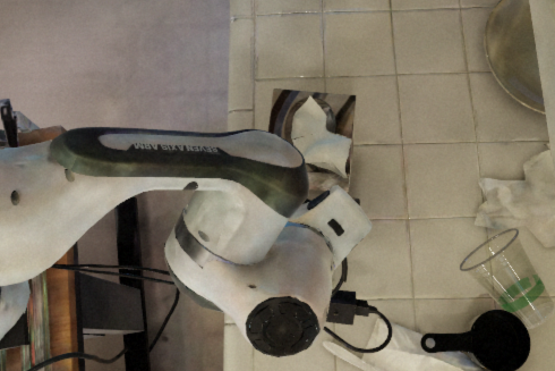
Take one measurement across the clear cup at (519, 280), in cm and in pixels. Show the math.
Physical size ≈ 12.9 cm
Endpoints: (482, 243), (553, 314)
Size in pixels = √((553 − 482)² + (314 − 243)²) = 100 px
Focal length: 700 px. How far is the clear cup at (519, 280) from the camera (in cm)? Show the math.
Depth = focal length × physical size ÷ size in pixels = 700 × 12.9 ÷ 100 = 90.3 cm
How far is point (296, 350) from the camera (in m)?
0.660
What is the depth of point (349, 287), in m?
0.984
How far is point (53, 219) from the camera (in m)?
0.544
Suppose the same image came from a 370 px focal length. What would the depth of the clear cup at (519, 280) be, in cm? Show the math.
Depth = focal length × physical size ÷ size in pixels = 370 × 12.9 ÷ 100 = 47.7 cm
